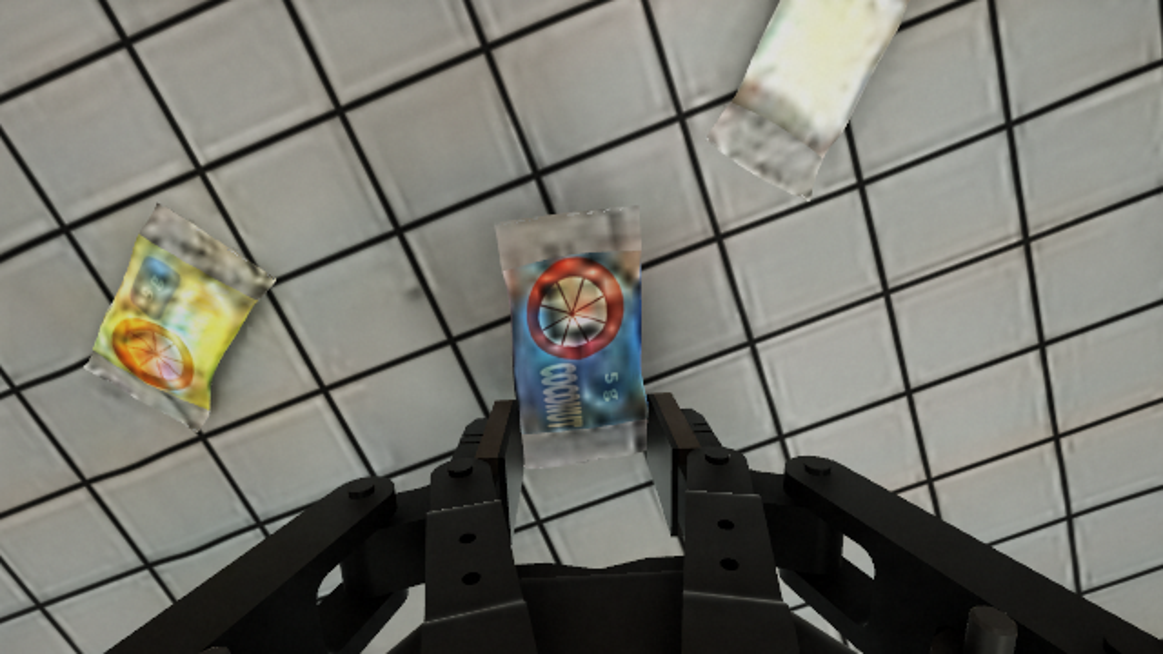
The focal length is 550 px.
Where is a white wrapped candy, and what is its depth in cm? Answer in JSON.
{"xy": [804, 80], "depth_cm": 15.5}
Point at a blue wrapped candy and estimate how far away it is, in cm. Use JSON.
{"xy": [596, 295], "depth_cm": 14.1}
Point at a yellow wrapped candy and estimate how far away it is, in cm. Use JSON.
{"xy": [178, 355], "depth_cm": 17.2}
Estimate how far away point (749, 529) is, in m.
0.081
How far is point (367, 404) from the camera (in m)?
0.188
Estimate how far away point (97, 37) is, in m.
0.154
